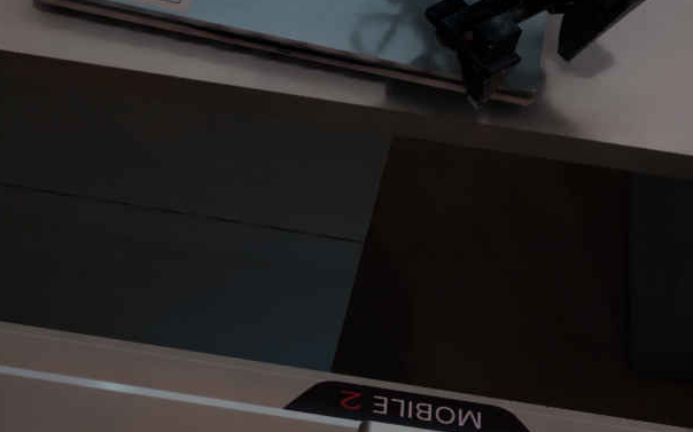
Quick one: depth of the spot at [421, 100]?
Answer: approximately 46.1 in
Quick one: depth of the spot at [372, 7]?
Answer: approximately 46.6 in
Quick one: depth of the spot at [224, 402]?
Answer: approximately 40.1 in
Quick one: depth of the spot at [296, 386]?
Answer: approximately 40.8 in
Quick one: depth of the spot at [331, 328]?
Answer: approximately 66.8 in
Quick one: depth of the spot at [481, 284]?
Answer: approximately 79.8 in
